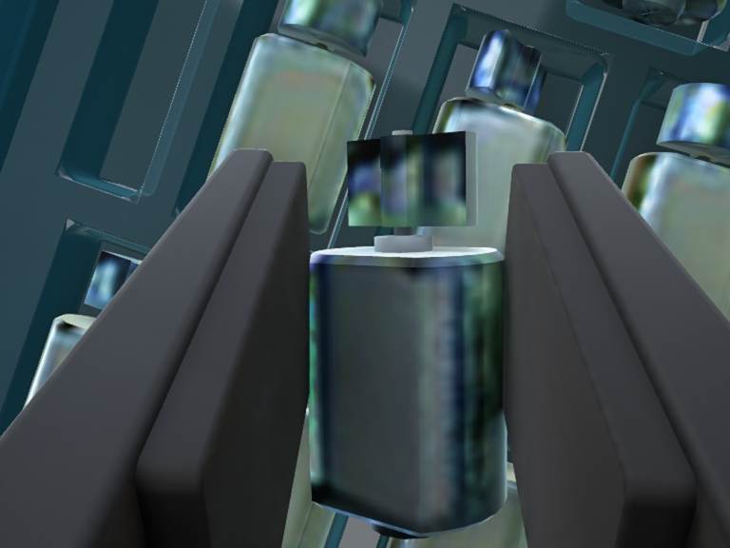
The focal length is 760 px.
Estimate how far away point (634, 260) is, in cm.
4.9
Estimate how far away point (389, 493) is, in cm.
6.9
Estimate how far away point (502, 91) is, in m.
0.113
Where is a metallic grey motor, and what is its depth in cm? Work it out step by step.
Pixel: (426, 470)
Endpoints: (404, 130), (408, 539)
Apparent size = √((408 − 404)² + (539 − 130)²) = 409 px
Actual size ≈ 3.8 cm
Distance from the camera = focal length × actual size / apparent size = 760 × 3.8 / 409 = 7.1 cm
